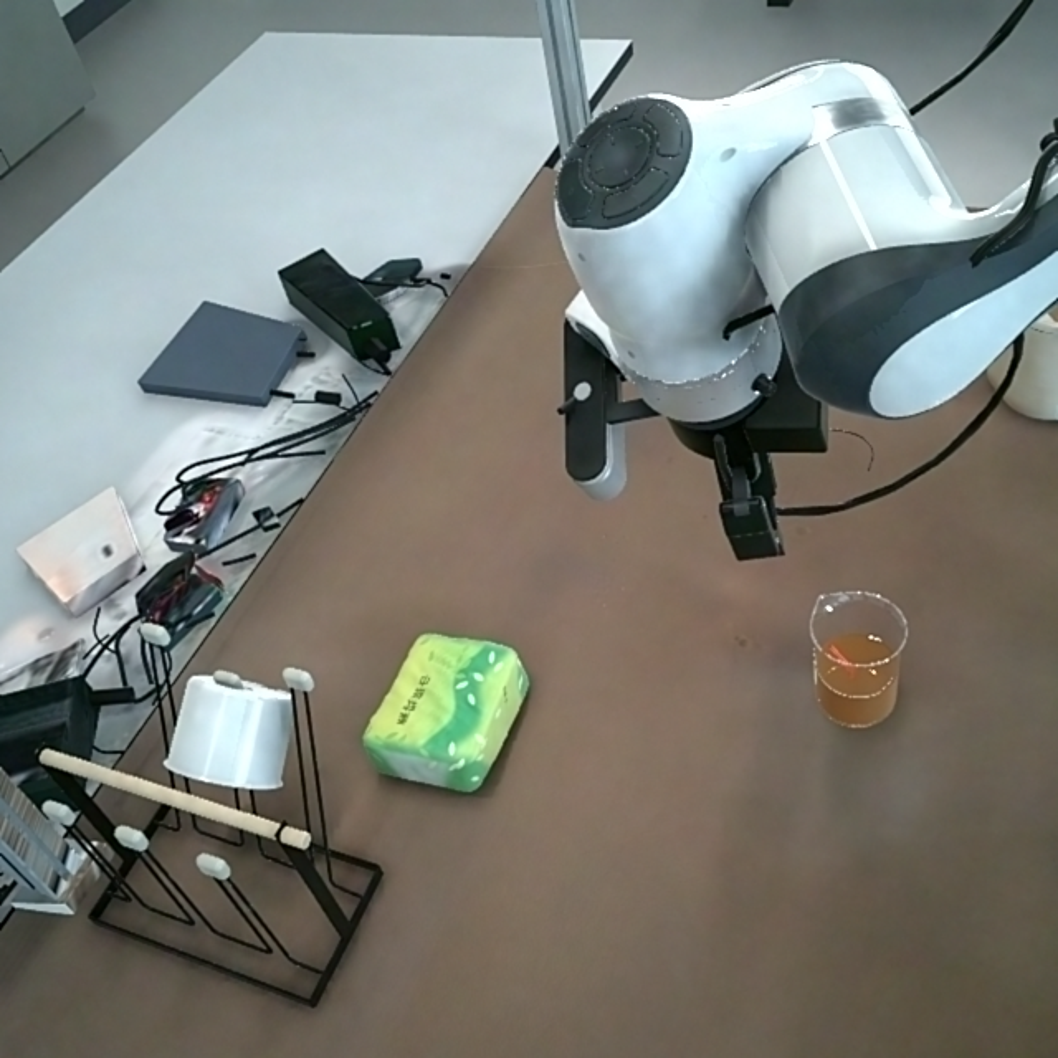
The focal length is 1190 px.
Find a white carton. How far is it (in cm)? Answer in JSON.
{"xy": [86, 574], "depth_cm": 127.6}
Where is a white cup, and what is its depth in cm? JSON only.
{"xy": [240, 746], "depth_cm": 92.7}
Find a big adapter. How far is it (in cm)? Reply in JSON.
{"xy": [367, 339], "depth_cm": 147.9}
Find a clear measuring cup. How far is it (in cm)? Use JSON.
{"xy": [878, 655], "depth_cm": 101.6}
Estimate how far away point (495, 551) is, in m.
1.241
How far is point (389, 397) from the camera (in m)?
1.429
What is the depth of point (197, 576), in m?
1.264
